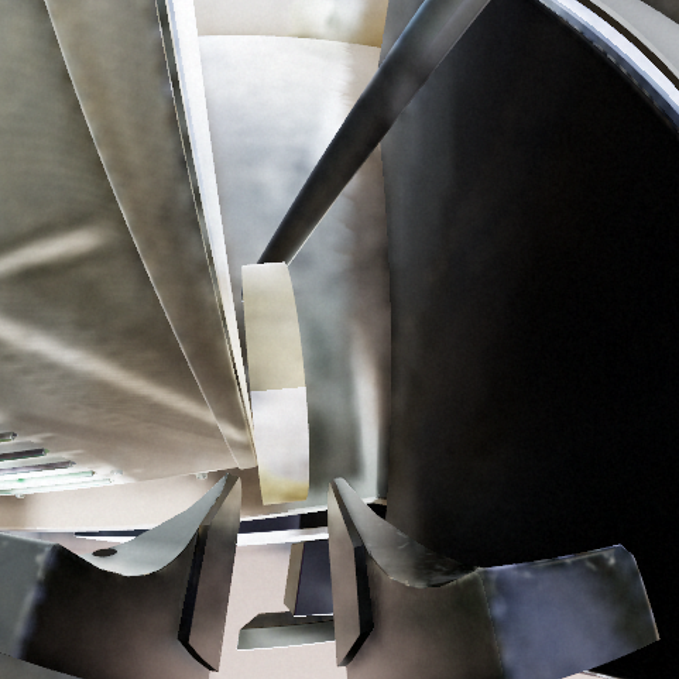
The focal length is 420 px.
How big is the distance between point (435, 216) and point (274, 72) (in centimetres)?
32.2

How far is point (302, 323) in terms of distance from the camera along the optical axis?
222 millimetres

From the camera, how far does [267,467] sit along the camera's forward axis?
11.5 cm

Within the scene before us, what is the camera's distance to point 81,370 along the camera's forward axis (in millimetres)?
67

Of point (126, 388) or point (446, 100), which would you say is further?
point (446, 100)

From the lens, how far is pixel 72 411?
8.2cm

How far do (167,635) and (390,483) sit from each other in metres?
0.137

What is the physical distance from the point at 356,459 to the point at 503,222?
0.426 ft

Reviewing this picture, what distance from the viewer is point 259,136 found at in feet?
0.995

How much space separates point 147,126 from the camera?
3.1 centimetres

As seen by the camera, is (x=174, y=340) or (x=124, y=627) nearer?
(x=124, y=627)

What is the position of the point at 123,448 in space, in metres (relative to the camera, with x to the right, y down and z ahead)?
(-0.068, 0.034, 0.115)

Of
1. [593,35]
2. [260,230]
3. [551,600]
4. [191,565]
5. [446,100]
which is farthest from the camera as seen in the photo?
[260,230]

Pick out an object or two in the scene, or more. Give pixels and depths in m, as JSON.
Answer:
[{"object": "long dark bar", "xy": [404, 79], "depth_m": 0.089}]

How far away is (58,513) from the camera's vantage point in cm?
15.4

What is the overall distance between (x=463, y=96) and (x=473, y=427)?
112mm

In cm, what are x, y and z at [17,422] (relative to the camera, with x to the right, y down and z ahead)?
(-8.0, 2.0, 8.0)

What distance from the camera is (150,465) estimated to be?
141mm
